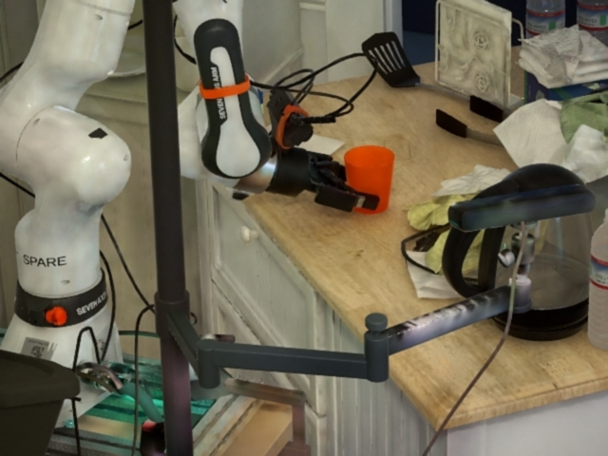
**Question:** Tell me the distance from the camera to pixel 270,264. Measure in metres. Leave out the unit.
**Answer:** 3.66

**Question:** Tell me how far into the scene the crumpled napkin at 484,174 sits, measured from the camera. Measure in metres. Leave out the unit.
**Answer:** 3.49

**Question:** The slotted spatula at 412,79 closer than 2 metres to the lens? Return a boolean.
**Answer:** False

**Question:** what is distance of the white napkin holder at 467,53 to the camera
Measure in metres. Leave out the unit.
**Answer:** 3.90

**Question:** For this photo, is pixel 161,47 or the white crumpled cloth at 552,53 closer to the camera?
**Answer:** pixel 161,47

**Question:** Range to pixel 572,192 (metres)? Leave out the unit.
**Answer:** 2.73

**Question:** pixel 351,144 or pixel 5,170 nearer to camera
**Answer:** pixel 5,170

